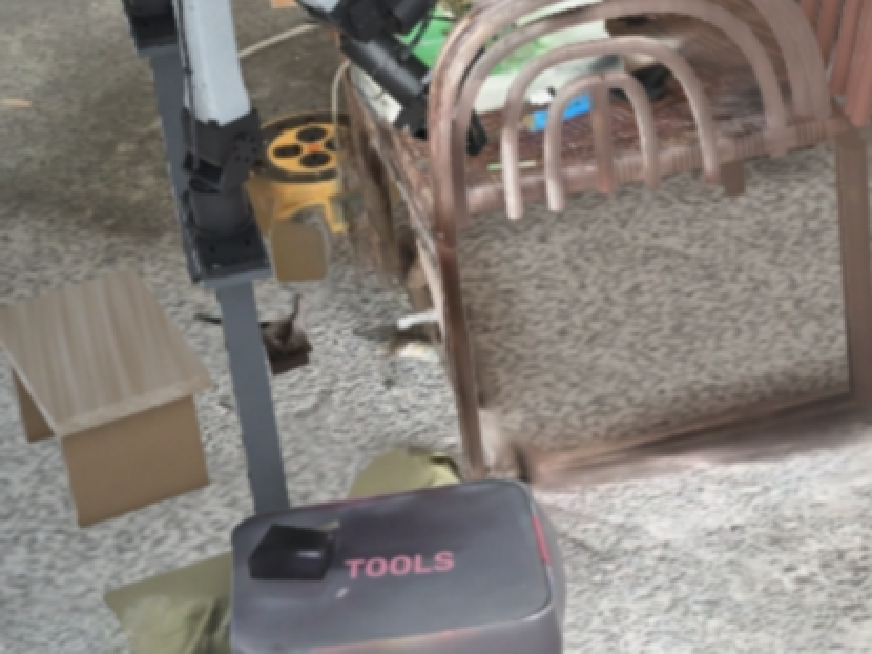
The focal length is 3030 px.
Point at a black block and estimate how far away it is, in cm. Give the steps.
Position in the image: (320, 547)
Opposite edges: (252, 552), (335, 552)
Apparent span = 335 - 252 = 83 px
Physical span ≈ 9.3 cm
Distance = focal length · physical span / apparent span = 3030 · 9.3 / 83 = 339.5 cm
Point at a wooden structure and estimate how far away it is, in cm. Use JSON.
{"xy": [118, 404], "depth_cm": 365.9}
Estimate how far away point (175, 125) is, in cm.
410.6
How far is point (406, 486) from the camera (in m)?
3.734
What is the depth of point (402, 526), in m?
3.454
